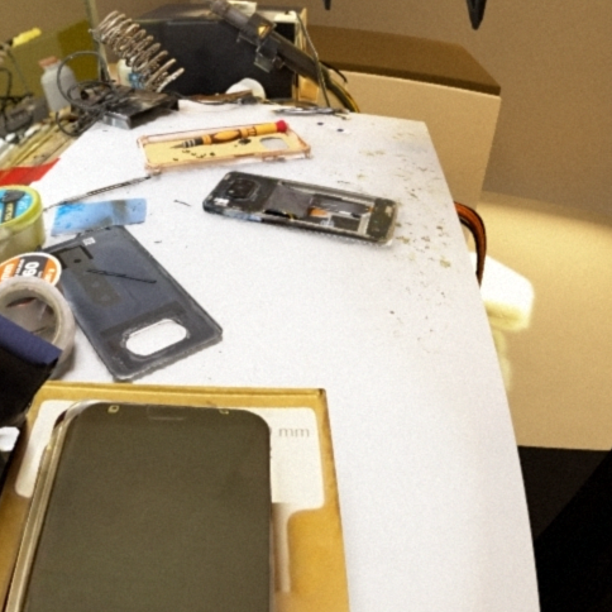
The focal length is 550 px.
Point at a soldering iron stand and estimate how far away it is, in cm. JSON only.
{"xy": [118, 115], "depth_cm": 62.0}
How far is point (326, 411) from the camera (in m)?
0.229
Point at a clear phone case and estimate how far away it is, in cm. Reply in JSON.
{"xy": [154, 163], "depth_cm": 52.1}
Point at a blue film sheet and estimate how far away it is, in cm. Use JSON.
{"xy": [90, 215], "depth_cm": 46.4}
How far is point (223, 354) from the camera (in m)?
0.336
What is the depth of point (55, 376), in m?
0.320
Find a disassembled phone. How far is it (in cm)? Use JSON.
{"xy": [330, 215], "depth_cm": 46.0}
